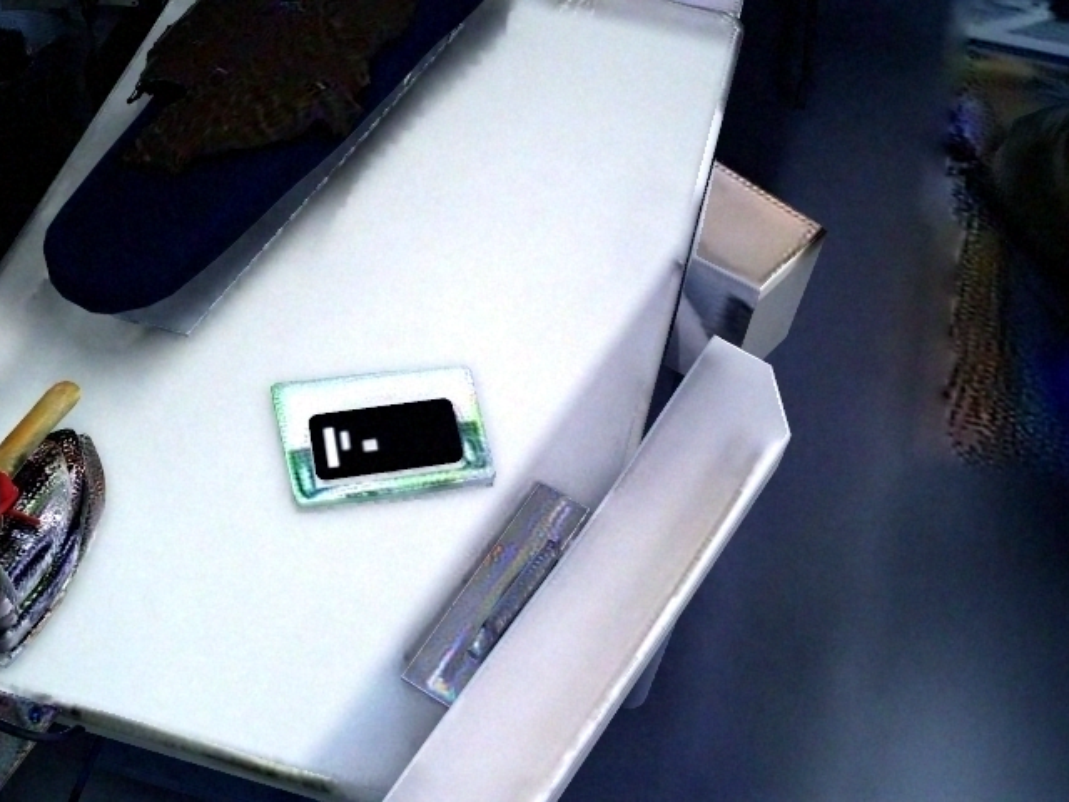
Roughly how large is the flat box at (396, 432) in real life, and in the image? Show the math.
Actual size ~ 21.4 cm
Edges: (282, 446), (483, 423)
Size in pixels = sqrt((483 - 282)**2 + (446 - 423)**2) = 202 px
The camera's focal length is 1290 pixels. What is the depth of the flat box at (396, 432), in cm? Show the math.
Depth = focal length * actual size / size in pixels = 1290 * 21.4 / 202 = 136.7 cm
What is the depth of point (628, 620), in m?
1.198
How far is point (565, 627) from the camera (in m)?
1.189
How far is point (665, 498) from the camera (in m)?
1.276
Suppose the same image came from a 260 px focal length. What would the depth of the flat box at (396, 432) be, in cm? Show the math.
Depth = focal length * actual size / size in pixels = 260 * 21.4 / 202 = 27.5 cm
